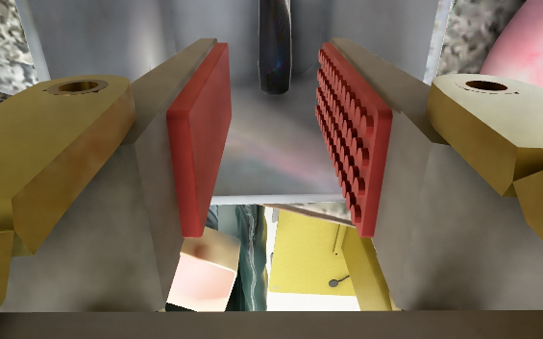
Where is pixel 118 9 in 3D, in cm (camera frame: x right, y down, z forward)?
(-5.9, -6.2, 14.1)

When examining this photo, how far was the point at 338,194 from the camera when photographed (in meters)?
0.124

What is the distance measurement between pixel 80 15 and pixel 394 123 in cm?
11.1

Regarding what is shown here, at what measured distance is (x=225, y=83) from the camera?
0.091 meters

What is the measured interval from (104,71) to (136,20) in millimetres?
40

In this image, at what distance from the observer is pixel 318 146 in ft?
0.495

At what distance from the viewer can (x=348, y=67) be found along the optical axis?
71mm

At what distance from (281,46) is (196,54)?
0.111m

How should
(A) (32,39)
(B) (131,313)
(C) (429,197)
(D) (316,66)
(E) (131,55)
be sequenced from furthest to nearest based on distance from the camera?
(D) (316,66), (E) (131,55), (A) (32,39), (C) (429,197), (B) (131,313)

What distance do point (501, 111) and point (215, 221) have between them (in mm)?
672

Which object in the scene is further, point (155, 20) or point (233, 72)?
point (233, 72)

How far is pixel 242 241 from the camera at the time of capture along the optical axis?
0.697 meters

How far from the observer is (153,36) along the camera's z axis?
179 millimetres

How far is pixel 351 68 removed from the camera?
0.071 m

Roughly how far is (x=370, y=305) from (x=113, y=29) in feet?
2.486

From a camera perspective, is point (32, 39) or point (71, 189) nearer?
point (71, 189)

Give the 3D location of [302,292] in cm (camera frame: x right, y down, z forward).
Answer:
(9.1, 36.2, 109.4)

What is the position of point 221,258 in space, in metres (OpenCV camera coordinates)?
(-0.079, 0.141, 0.587)

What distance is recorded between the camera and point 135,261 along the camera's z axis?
0.142 feet

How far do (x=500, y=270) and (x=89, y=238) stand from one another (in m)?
0.048

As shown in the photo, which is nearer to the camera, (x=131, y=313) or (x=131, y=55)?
(x=131, y=313)

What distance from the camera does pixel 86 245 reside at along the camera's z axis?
0.138 ft

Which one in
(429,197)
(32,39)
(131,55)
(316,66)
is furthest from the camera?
(316,66)
